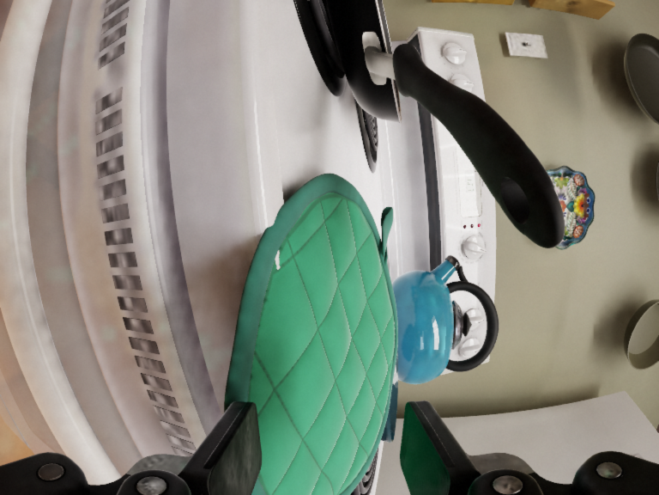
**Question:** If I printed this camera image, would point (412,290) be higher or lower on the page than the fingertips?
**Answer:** higher

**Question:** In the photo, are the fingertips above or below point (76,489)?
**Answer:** above

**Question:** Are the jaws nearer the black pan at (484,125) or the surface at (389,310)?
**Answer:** the black pan at (484,125)

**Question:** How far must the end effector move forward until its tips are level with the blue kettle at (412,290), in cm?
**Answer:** 39 centimeters

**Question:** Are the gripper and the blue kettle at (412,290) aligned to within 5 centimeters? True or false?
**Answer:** false

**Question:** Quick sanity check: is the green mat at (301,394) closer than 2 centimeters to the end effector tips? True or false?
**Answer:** false

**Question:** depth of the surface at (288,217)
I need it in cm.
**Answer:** 11 centimeters

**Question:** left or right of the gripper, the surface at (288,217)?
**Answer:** left

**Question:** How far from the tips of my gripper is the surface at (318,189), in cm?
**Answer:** 10 centimeters

